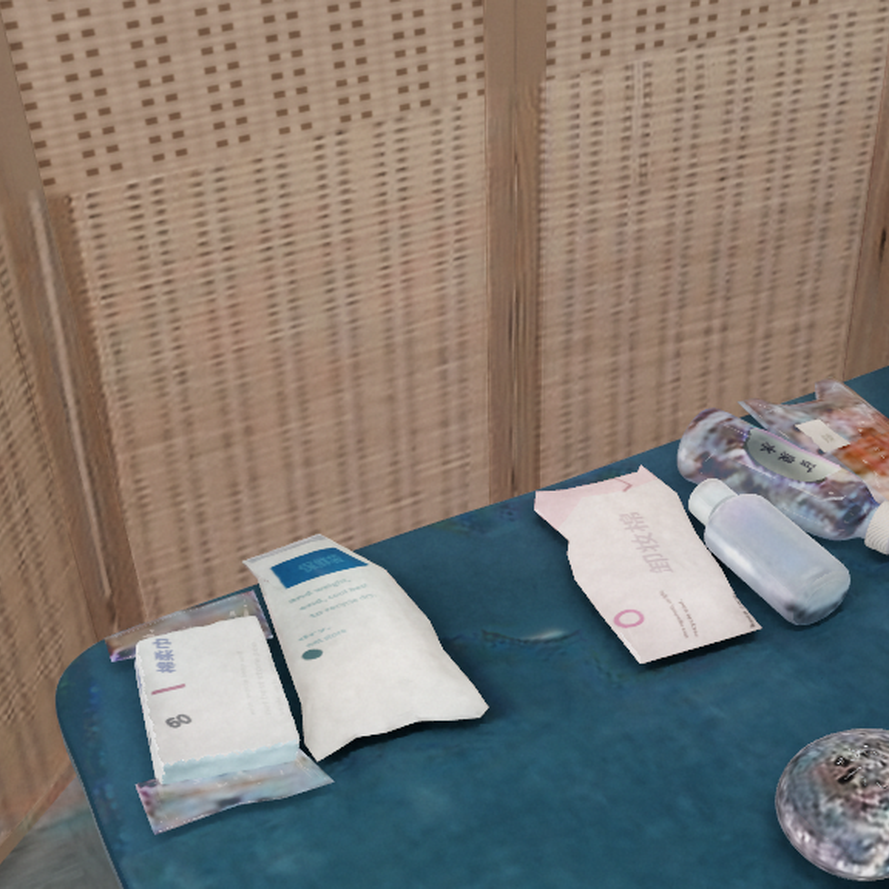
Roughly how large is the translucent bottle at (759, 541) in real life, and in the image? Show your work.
True size ≈ 10.0 cm
Edge pixels: (719, 505), (833, 609)
Apparent size = √((833 - 719)² + (609 - 505)²) = 154 px
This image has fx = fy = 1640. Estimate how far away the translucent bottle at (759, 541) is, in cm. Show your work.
Depth = focal length × true size / apparent size = 1640 × 10.0 / 154 = 106.5 cm
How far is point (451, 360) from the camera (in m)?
1.838
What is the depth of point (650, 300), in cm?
191.8
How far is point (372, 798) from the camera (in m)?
0.915
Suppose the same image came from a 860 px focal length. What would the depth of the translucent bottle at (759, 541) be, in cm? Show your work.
Depth = focal length × true size / apparent size = 860 × 10.0 / 154 = 55.8 cm
